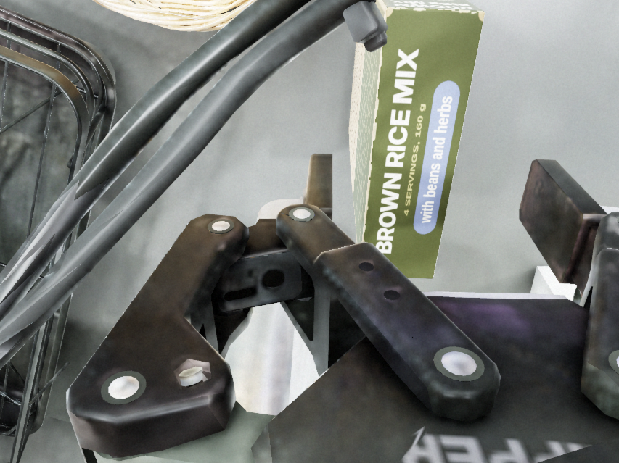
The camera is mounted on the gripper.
Operator: With the spot at [207, 142] as zero, what's the depth of the spot at [33, 146]?
(A) 15 centimetres
(B) 51 centimetres
(C) 28 centimetres
Robot: (C)
Operator: For this image, determine the depth of the spot at [279, 161].
(A) 25 centimetres
(B) 38 centimetres
Robot: (B)
Operator: Please report the distance between the lens and the spot at [240, 345].
(A) 8 centimetres
(B) 4 centimetres
(C) 16 centimetres
(D) 32 centimetres
Robot: (D)
Operator: So how far away from us is the spot at [577, 190] in this picture?
(A) 7 centimetres
(B) 3 centimetres
(C) 1 centimetre
(D) 14 centimetres
Robot: (D)
Operator: Kindly provide the distance between the spot at [345, 19] and the spot at [33, 146].
(A) 35 centimetres
(B) 24 centimetres
(C) 12 centimetres
(D) 17 centimetres
Robot: (A)
Operator: From this vantage point, how far off is the spot at [430, 30]?
(A) 8 centimetres
(B) 4 centimetres
(C) 16 centimetres
Robot: (C)
Operator: What's the distance to the spot at [345, 19] from the camera position?
(A) 2 centimetres
(B) 1 centimetre
(C) 4 centimetres
(D) 7 centimetres
Robot: (D)
